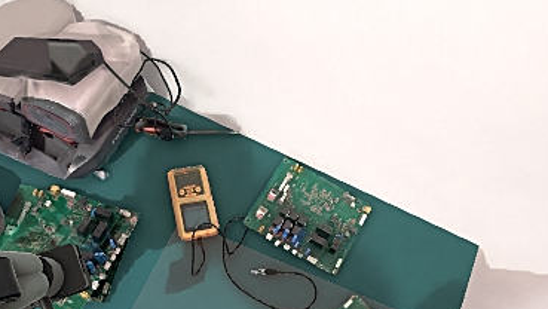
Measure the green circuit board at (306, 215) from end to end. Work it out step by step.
Actual size ≈ 20.4 cm
Endpoints: (263, 190), (353, 242)
Apparent size = √((353 - 263)² + (242 - 190)²) = 104 px
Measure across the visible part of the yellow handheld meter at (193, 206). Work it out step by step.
Actual size ≈ 16.1 cm
Endpoints: (186, 167), (202, 250)
Apparent size = √((202 - 186)² + (250 - 167)²) = 85 px
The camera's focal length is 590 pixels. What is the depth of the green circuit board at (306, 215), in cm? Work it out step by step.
Depth = focal length · actual size / apparent size = 590 · 20.4 / 104 = 115.7 cm
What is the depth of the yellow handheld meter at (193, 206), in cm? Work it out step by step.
Depth = focal length · actual size / apparent size = 590 · 16.1 / 85 = 111.8 cm
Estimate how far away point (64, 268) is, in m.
0.803
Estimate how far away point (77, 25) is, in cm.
101.4
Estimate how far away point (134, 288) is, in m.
1.011
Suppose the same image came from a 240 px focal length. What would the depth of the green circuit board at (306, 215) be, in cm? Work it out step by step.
Depth = focal length · actual size / apparent size = 240 · 20.4 / 104 = 47.1 cm
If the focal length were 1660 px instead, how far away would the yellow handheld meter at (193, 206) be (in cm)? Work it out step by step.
Depth = focal length · actual size / apparent size = 1660 · 16.1 / 85 = 314.4 cm
